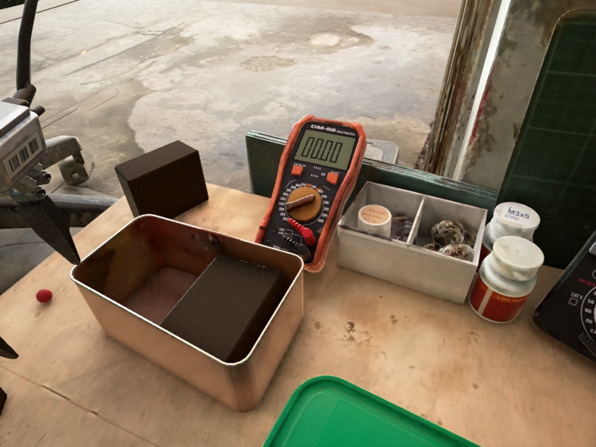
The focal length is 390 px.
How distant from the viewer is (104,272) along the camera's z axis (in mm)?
396

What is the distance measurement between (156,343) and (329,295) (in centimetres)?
18.6

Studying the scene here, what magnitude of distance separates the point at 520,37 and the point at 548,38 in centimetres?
2.2

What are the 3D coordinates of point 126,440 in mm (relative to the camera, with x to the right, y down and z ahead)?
(-144, 182, 329)

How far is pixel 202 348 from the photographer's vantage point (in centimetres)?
32.7

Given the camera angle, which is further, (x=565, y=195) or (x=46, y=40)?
(x=46, y=40)

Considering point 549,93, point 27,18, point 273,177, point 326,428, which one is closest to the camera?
point 27,18

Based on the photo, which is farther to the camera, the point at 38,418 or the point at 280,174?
the point at 280,174

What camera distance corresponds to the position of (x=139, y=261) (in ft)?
1.440

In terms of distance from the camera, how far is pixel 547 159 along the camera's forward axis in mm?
388

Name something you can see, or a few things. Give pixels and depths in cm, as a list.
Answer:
- black banana plug [298,247]: 40.9 cm
- white capped red bottle [497,300]: 38.2 cm

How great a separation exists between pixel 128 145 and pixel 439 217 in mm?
817

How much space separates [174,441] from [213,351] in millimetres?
83

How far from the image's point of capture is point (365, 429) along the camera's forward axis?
0.874ft

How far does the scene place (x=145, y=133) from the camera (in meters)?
1.040

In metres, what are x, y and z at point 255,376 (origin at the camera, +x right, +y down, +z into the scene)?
(-0.035, 0.125, 0.321)

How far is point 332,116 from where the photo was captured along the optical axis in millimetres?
1086

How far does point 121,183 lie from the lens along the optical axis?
19.60 inches
